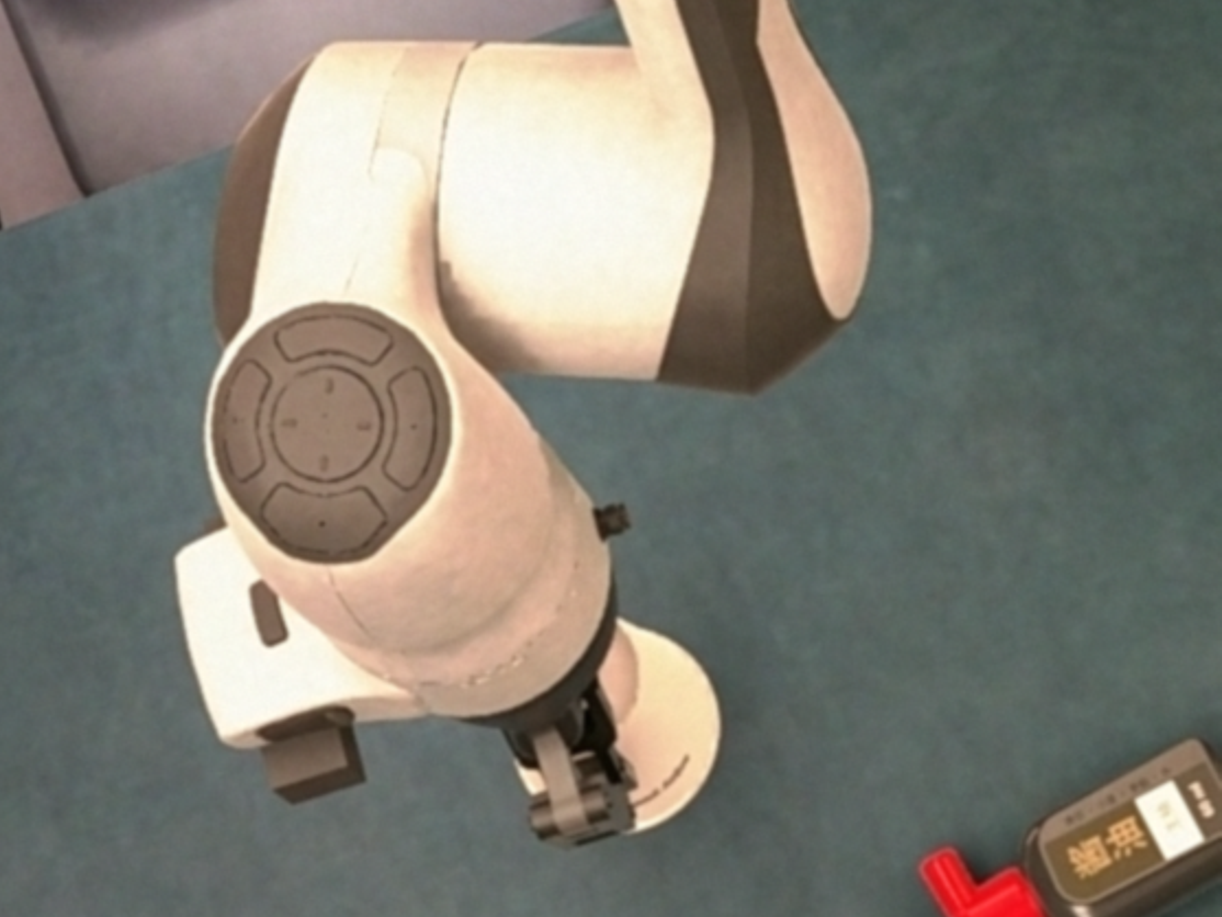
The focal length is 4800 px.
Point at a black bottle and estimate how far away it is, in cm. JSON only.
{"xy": [1087, 858], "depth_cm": 166.4}
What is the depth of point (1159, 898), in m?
1.66
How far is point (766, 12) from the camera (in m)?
1.32
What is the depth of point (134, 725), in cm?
178.7
